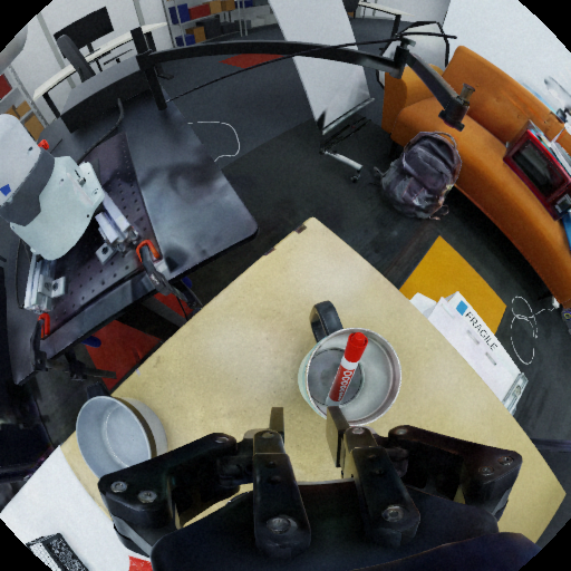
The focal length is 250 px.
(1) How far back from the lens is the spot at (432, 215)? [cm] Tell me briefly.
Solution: About 127.9 cm.
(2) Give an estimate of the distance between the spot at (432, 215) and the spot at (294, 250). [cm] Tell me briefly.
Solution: Looks like 129.2 cm.
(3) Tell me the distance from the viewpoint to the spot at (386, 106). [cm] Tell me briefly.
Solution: It's 112.1 cm away.
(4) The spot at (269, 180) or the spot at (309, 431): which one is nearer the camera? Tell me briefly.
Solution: The spot at (309, 431) is closer.
